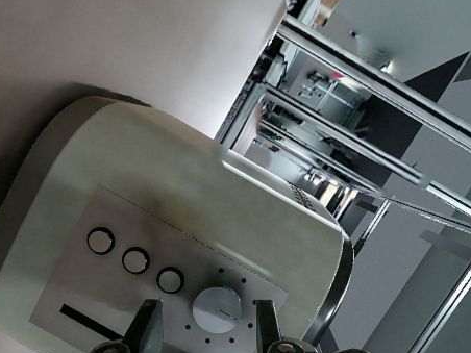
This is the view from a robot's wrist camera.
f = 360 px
Tell me the up/down offset of point (23, 101) relative to the end effector's line of sight in the wrist image. [centimeters]
Answer:
9.8 cm up
I want to know the distance between the gripper fingertips and point (138, 268). [centimeters]
Answer:
4.4 cm
In the gripper frame, how far must I translate up or down so I'm aligned with point (311, 251) (centimeters)?
Answer:
2.6 cm up
Where is point (311, 251) left-right relative to the gripper fingers, and how far (centimeters)?
Answer:
4.8 cm right
left shift needed to align gripper with point (23, 101)? Yes or no?
Answer:
yes
How far forward until the jaws are level with point (311, 251) (centimeters)?
Answer:
2.2 cm
